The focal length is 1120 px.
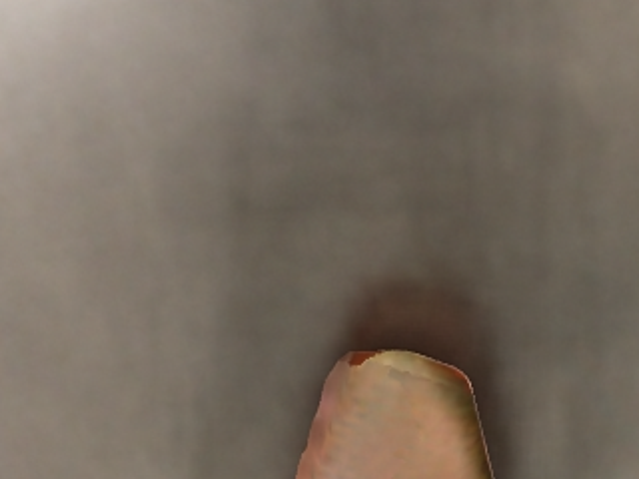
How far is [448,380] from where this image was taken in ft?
0.387

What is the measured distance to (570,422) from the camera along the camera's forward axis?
130 mm

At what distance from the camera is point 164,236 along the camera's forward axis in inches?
4.70

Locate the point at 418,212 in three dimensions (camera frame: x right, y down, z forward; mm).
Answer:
(10, -3, 115)

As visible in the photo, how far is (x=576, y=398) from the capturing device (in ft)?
0.419

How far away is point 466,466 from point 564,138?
0.038 metres

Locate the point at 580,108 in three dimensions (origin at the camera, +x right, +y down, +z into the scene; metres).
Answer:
(0.025, -0.013, 0.107)

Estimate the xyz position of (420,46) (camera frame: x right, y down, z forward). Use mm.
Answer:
(10, -18, 104)

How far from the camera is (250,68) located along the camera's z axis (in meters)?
0.107

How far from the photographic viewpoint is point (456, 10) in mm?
102

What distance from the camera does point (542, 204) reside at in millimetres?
113

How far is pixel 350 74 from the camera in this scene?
0.107 metres

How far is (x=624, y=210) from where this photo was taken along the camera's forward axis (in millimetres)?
113
